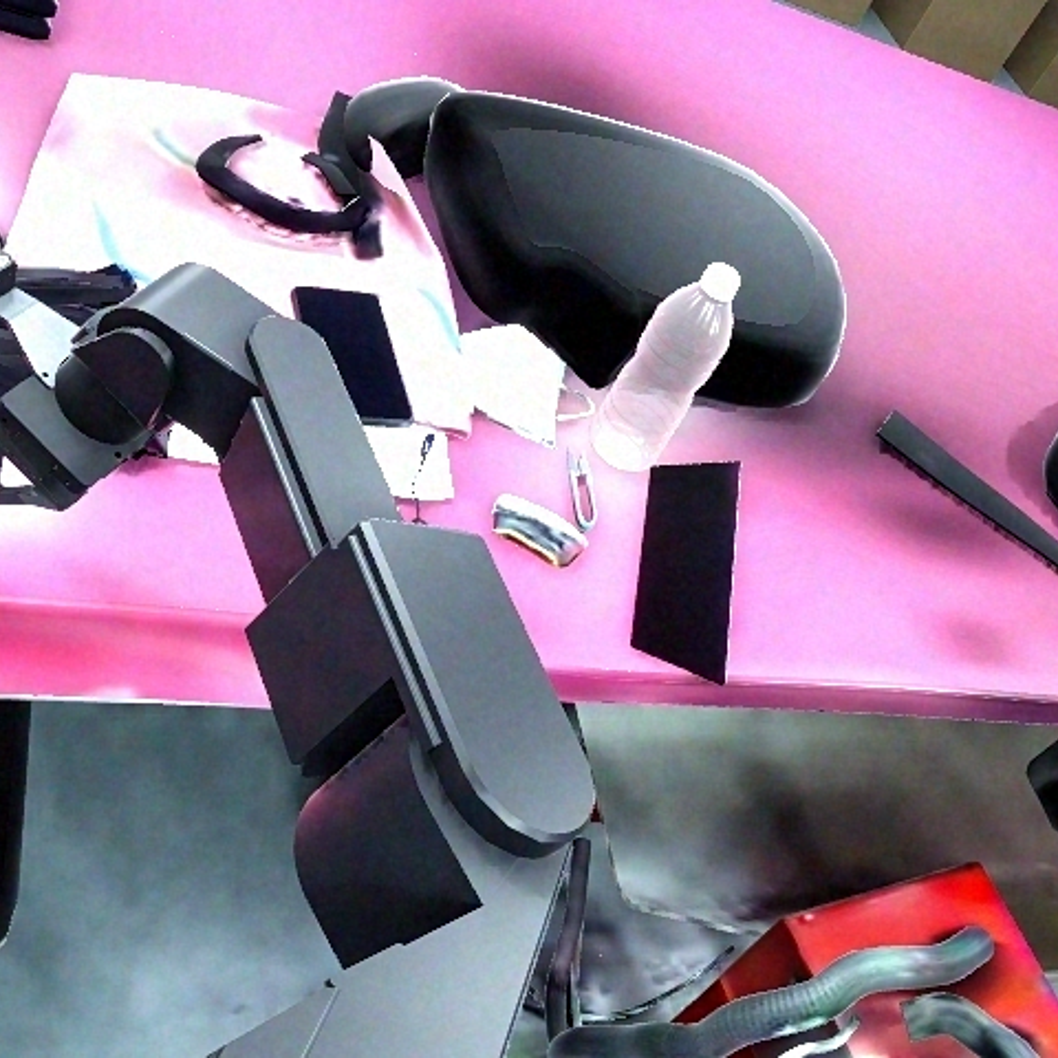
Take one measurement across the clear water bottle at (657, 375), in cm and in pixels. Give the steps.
Physical size: about 6.1 cm
Opposite edges: (632, 359), (691, 396)
Size in the image = sqrt((691 - 632)^2 + (396 - 359)^2) = 70 px
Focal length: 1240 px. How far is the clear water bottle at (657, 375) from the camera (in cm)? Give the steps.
Distance = focal length * physical size / size in the image = 1240 * 6.1 / 70 = 108.1 cm
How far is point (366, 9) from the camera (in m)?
1.540
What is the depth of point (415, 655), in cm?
52.6
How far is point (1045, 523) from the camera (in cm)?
143.3
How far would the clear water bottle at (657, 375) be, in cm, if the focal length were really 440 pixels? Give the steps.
Distance = focal length * physical size / size in the image = 440 * 6.1 / 70 = 38.3 cm
